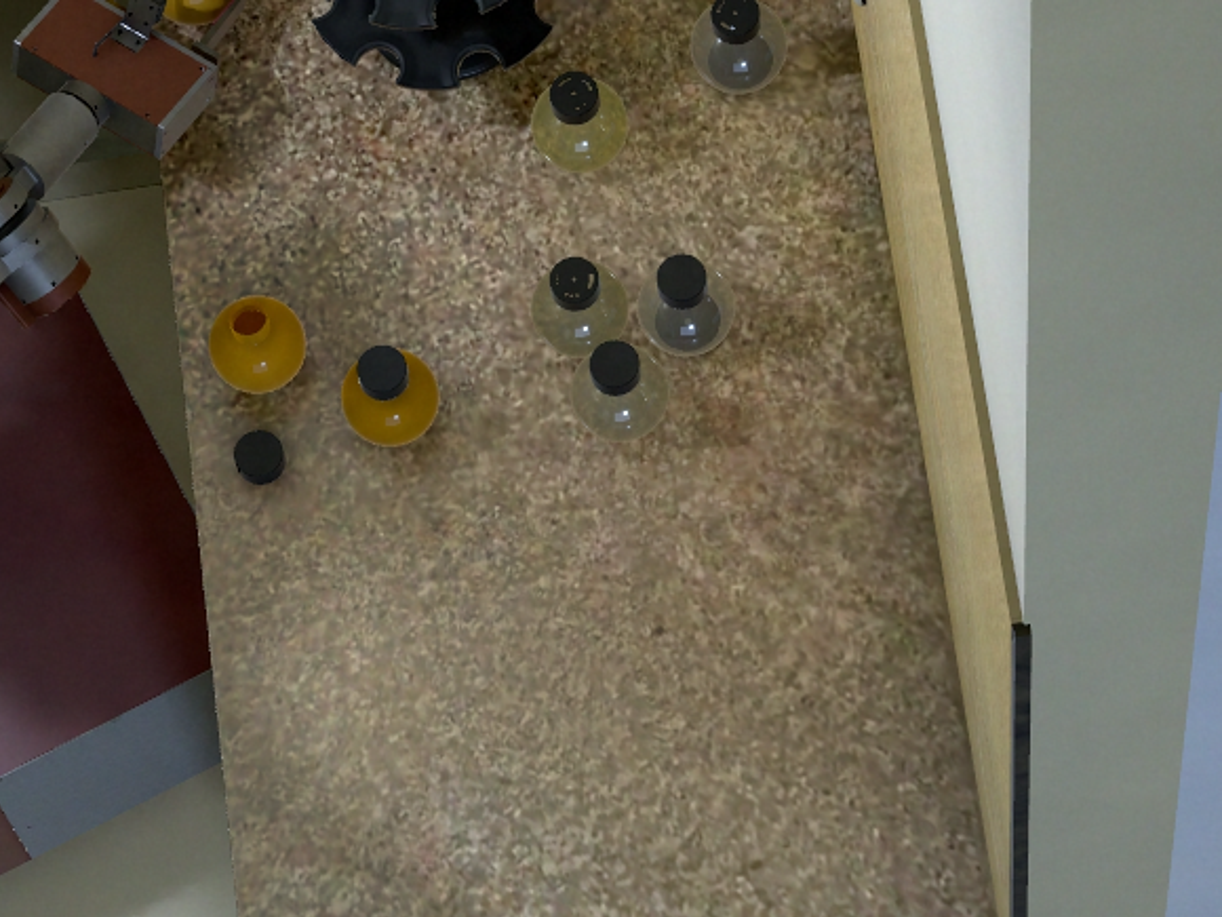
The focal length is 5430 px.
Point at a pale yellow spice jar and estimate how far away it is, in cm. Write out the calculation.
Position in the image: (599, 135)
Opposite edges: (530, 125), (627, 125)
Apparent size = 627 - 530 = 97 px
Physical size ≈ 8.1 cm
Depth = focal length × physical size / apparent size = 5430 × 8.1 / 97 = 453.4 cm
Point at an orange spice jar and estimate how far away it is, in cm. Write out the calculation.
Position in the image: (266, 336)
Opposite edges: (257, 295), (257, 394)
Apparent size = 394 - 295 = 99 px
Physical size ≈ 8.2 cm
Depth = focal length × physical size / apparent size = 5430 × 8.2 / 99 = 449.8 cm
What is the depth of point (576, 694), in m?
4.426
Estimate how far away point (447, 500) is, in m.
4.494
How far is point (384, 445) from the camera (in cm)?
448.7
